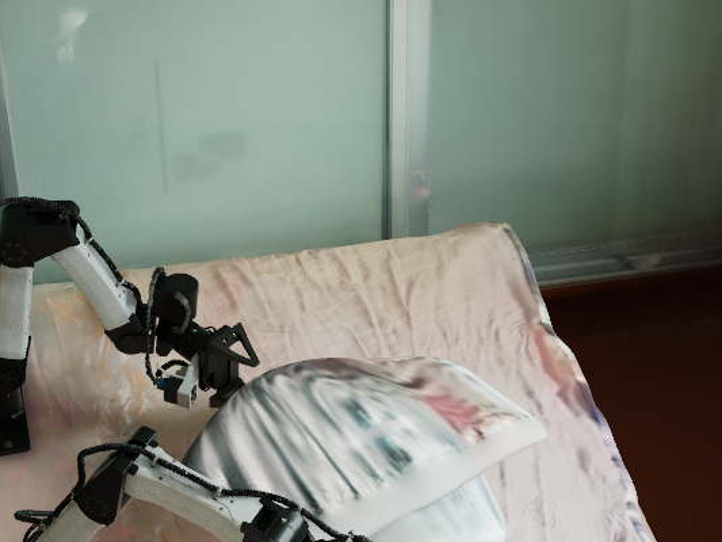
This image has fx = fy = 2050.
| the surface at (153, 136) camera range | 394 centimeters |
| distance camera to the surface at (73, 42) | 379 centimeters |
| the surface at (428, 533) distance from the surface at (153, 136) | 123 centimeters |
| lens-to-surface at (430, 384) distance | 328 centimeters |
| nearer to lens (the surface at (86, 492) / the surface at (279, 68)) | the surface at (86, 492) |
